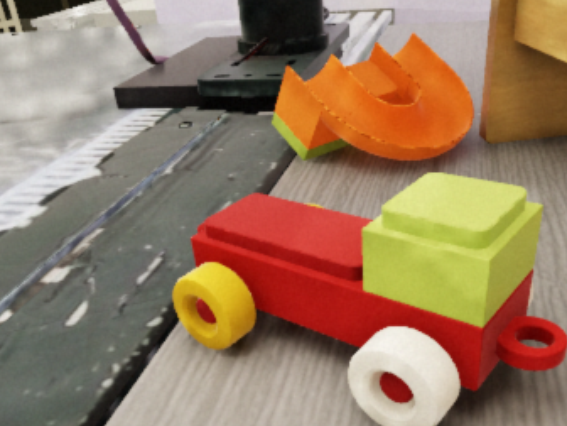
3D dist the surface at column 421, row 70 to the surface at column 471, row 288 ... 0.251 m.
3D dist the surface at column 142, row 342 to the surface at column 483, row 186 ... 0.111 m.
3D dist the surface at column 469, row 399 to the surface at column 198, row 93 ... 0.316 m.
the surface at column 469, row 399 depth (from camera) ... 0.154 m.
the surface at column 421, row 70 range from camera ... 0.361 m.
the surface at column 471, row 288 distance from lens ... 0.132 m.
lens-to-surface at column 468, row 320 distance ... 0.136 m.
